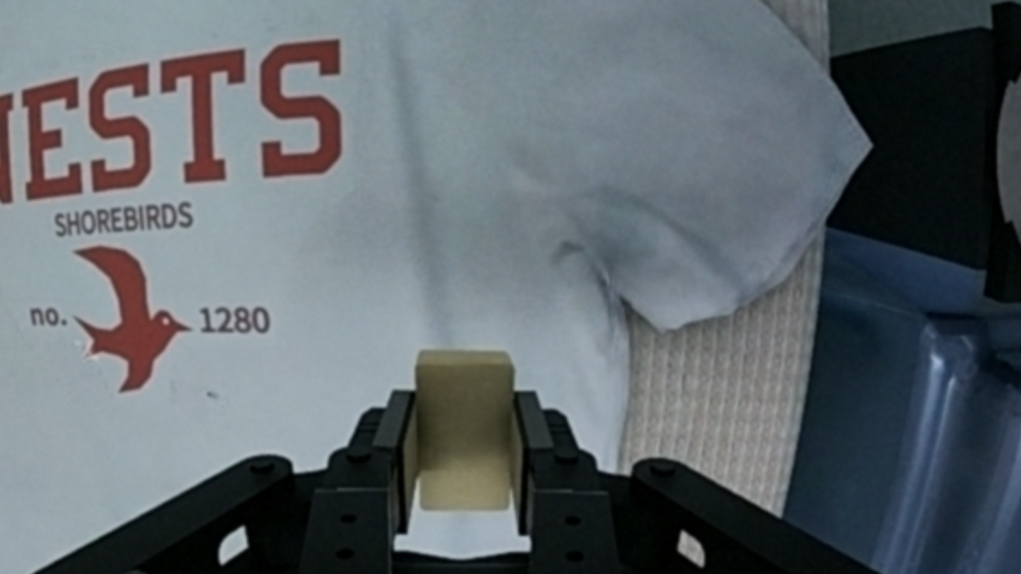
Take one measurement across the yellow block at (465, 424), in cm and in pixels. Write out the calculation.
Real size ≈ 4.4 cm
Opposite edges: (465, 349), (465, 512)
Apparent size = 512 − 349 = 163 px
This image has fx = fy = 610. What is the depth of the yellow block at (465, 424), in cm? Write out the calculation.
Depth = focal length × real size ÷ apparent size = 610 × 4.4 ÷ 163 = 16.5 cm
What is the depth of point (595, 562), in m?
0.08
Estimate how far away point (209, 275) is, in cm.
26.6
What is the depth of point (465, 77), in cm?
24.3
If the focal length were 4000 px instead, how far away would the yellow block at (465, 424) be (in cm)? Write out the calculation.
Depth = focal length × real size ÷ apparent size = 4000 × 4.4 ÷ 163 = 108.0 cm
